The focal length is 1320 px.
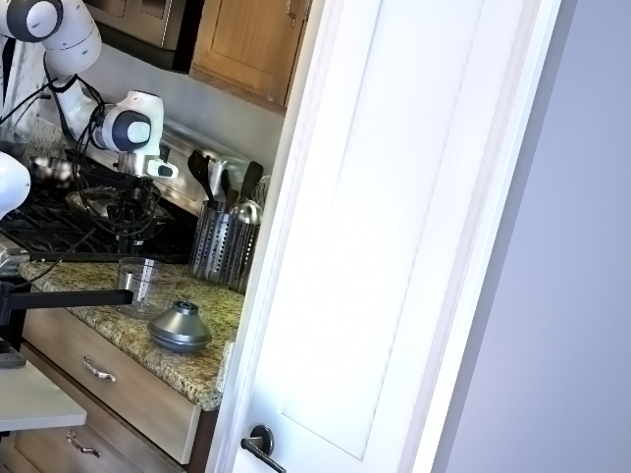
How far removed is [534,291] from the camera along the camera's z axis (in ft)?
6.896

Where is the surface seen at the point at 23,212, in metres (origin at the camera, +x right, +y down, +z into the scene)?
(-0.769, -0.063, 3.483)

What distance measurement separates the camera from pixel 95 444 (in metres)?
2.845

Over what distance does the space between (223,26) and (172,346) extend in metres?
0.812

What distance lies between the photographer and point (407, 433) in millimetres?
2154

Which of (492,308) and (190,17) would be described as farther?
(190,17)

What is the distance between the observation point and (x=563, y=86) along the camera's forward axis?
78.08 inches

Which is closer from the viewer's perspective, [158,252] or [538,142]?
[538,142]

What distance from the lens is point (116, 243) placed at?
331.6 cm

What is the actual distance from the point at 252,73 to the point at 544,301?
1.103 m

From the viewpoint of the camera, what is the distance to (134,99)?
2.808 m

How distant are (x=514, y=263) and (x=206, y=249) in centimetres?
133.2

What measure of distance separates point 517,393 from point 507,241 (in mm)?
287

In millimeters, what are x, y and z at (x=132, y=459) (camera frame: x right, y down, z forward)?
(-377, 461, 2723)

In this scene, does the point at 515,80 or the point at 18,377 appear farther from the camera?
the point at 18,377

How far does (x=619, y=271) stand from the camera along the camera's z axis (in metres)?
2.236

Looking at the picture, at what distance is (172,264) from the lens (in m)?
3.347
